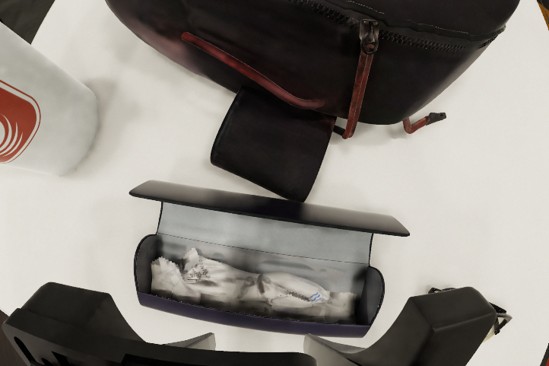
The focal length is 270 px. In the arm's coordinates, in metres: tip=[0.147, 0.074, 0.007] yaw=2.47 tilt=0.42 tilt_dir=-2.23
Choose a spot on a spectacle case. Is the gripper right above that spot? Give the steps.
Spectacle case: at (323, 230)
Spot straight below the gripper: (260, 323)
Gap right in the picture ≈ 0.046 m
Gap up in the picture ≈ 0.061 m
Picture right, in the arm's axes = (cos(yaw), sin(yaw)) = (cos(2.47), sin(2.47)) = (-0.783, 0.622)
Picture up, in the arm's axes = (-sin(yaw), cos(yaw)) = (-0.622, -0.783)
Move = gap right · picture right + gap up · picture up = 0.046 · (-0.783, 0.622) + 0.061 · (-0.622, -0.783) = (-0.074, -0.019) m
Target = tip + move = (0.147, 0.074) + (-0.074, -0.019) = (0.073, 0.055) m
Distance to move = √((-0.074)² + (-0.019)²) = 0.076 m
Lined up (within 0.02 m)? 0.076 ≥ 0.02, so no
